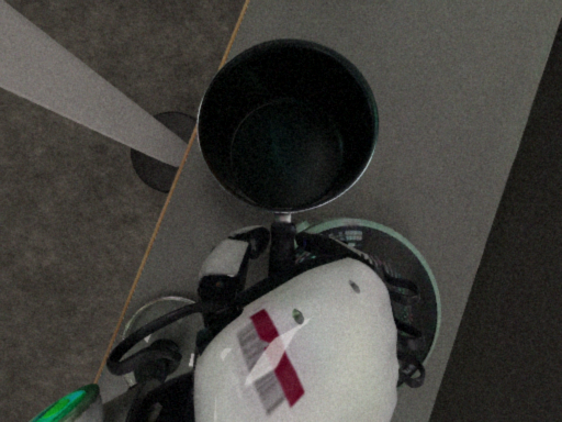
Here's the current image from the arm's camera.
### Give me the direct distance from the black pot at pixel 288,153 to the point at 547,293. Tell me briefly.
Looks like 1274 millimetres.

### What distance separates the black pot at pixel 288,153 from the camera? Tell me briefly.
Around 260 millimetres.

### Depth reading at the point at 420,141? Tell me briefly.
It's 332 millimetres away.

### Give the depth of the point at 258,247 relative to the camera. Tell me briefly.
160 millimetres, roughly.

### Let me check the distance from the point at 258,247 to the point at 153,256. Tell me briefly.
It's about 283 millimetres.

### For this image, determine the depth of the point at 547,293. Tell me briefly.
713 millimetres, roughly.

